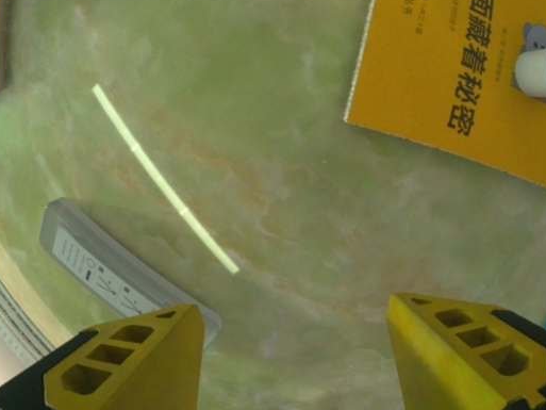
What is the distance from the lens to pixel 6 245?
19.0 cm

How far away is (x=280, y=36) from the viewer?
12.5 cm

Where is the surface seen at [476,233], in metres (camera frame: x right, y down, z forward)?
(0.120, 0.019, 0.146)

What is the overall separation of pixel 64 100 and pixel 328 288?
0.198m

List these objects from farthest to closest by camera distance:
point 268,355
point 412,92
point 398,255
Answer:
point 268,355 → point 398,255 → point 412,92

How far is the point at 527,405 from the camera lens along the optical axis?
2.6 centimetres

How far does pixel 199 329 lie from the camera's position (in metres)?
0.093

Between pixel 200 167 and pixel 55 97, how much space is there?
0.368 ft

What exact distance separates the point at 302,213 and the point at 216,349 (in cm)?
12.0

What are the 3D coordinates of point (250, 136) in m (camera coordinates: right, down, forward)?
(-0.011, -0.033, 0.142)

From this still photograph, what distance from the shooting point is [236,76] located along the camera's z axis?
133 millimetres

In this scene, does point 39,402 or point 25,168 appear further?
point 25,168

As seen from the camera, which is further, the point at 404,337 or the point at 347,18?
the point at 347,18

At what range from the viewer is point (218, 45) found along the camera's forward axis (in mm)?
129

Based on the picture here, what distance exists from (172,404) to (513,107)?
18.3cm

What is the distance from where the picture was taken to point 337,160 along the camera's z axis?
0.141m

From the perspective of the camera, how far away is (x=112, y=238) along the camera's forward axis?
170 millimetres
